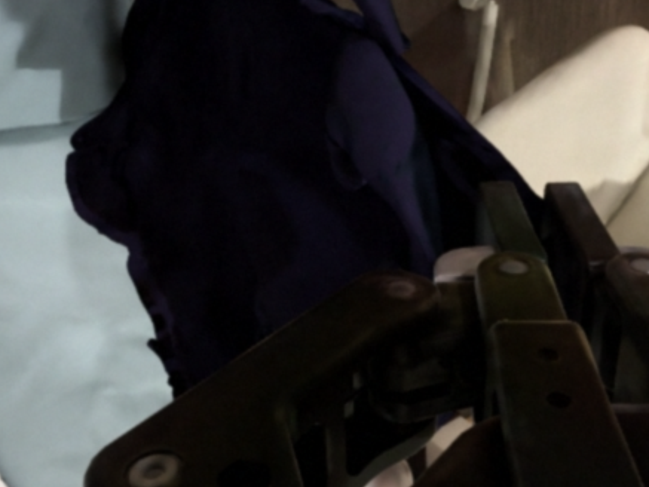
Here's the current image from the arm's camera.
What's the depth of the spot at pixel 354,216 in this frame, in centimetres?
26.6 cm
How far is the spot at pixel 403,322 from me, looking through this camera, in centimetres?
11.2 cm
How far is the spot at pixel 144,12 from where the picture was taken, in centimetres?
58.8 cm
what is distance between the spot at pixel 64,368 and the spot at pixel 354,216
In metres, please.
0.486 m
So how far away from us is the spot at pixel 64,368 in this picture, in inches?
26.8 in
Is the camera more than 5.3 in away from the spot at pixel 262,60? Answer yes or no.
yes
